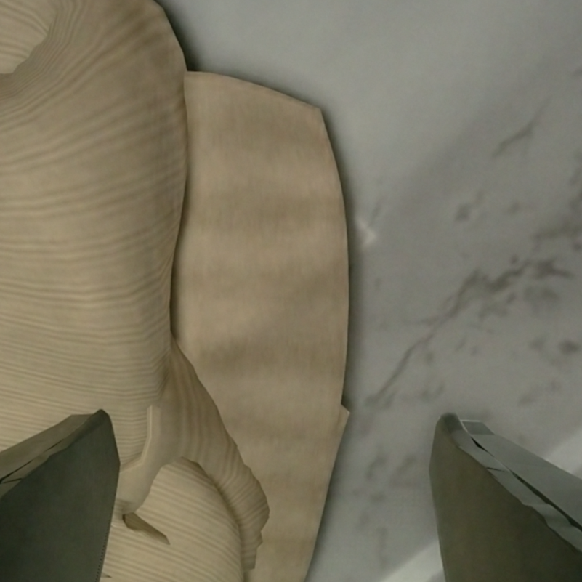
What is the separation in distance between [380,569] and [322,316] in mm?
50

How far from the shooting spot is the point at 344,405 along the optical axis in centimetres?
13.6

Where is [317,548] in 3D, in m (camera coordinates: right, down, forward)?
(0.005, 0.046, 0.144)

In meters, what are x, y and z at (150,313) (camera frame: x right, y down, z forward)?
(-0.022, 0.003, 0.126)

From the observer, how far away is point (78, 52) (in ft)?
0.378

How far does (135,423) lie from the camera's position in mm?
133

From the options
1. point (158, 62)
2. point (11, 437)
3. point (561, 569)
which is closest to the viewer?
point (561, 569)

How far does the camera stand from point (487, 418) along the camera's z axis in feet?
0.442

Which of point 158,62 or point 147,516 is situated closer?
point 158,62

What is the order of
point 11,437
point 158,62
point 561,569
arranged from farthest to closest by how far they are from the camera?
1. point 11,437
2. point 158,62
3. point 561,569

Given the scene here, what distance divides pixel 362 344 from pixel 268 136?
0.037m

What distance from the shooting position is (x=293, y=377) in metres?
0.132

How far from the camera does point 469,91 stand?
0.394ft

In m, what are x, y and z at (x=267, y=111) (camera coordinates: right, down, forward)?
(-0.003, -0.026, 0.119)

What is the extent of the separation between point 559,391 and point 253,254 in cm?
5.5

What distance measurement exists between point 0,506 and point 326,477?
72 millimetres

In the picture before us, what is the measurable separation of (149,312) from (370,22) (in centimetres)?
5.4

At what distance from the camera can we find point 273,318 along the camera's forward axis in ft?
0.423

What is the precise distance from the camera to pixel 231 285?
128mm

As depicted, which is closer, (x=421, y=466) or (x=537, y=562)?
(x=537, y=562)

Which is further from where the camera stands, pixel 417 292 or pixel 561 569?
pixel 417 292

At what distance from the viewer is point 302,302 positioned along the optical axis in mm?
128
